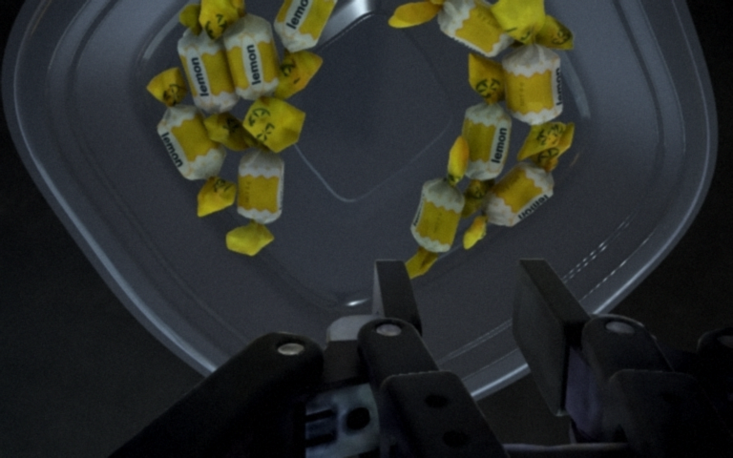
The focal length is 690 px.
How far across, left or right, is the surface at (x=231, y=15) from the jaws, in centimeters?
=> 6.2 cm to the left
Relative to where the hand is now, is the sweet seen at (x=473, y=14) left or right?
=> right
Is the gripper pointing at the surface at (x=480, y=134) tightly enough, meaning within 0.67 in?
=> no
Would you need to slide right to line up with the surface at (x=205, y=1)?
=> no
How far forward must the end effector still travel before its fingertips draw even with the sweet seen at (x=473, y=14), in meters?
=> 0.065 m
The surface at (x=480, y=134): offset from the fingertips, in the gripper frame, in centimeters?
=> 1.8 cm to the right, 2.8 cm up, 6.8 cm forward
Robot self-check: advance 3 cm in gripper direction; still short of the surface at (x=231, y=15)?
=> yes
